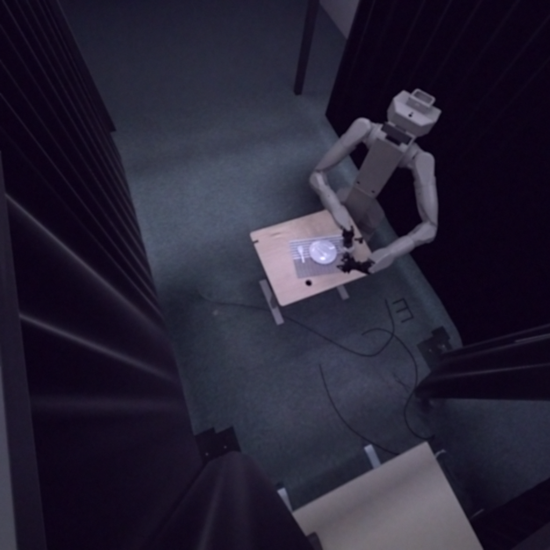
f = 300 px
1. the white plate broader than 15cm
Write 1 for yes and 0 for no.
1
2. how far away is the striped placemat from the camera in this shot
Looks like 216cm.
